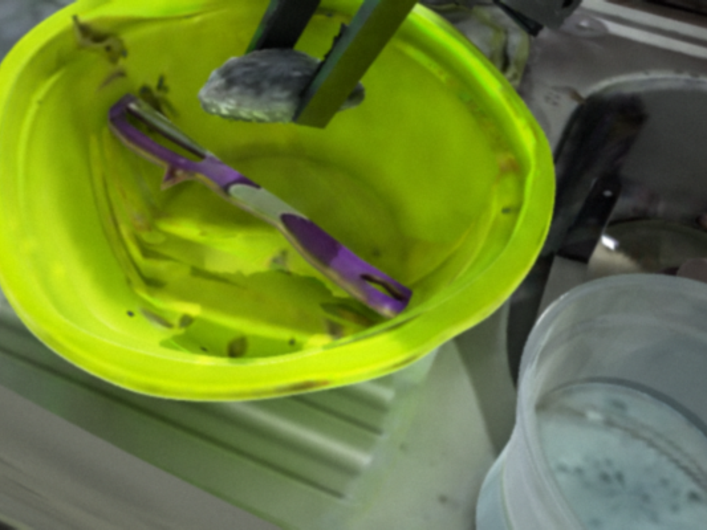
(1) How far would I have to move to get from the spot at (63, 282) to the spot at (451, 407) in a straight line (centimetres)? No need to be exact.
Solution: 18 cm.
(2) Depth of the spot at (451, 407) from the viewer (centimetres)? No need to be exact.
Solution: 30 cm.
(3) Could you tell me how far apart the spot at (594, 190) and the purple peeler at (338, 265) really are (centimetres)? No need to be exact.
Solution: 30 cm.
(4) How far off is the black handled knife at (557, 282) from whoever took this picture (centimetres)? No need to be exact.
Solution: 48 cm.
